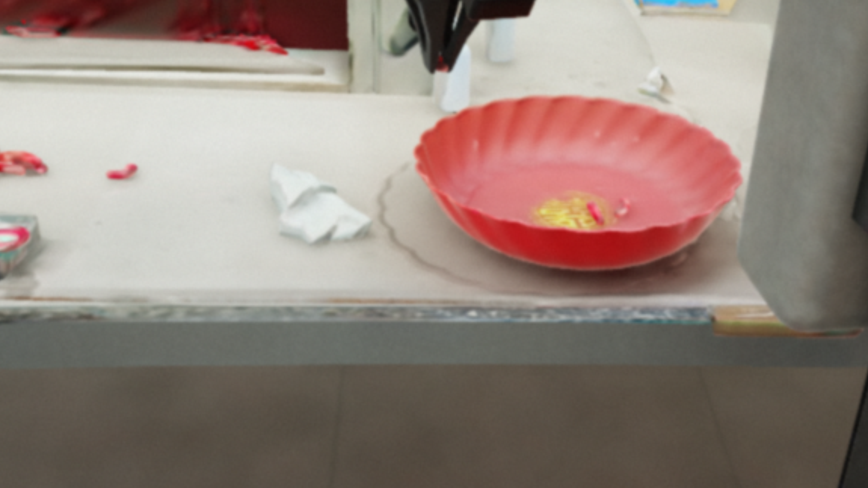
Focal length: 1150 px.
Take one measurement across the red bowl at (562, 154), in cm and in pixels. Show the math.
Real size: about 24.3 cm
Edge pixels: (415, 168), (733, 195)
Apparent size = sqrt((733 - 415)^2 + (195 - 168)^2) = 319 px
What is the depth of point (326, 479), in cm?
165.8
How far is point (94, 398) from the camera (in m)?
1.775
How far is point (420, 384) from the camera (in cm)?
186.8
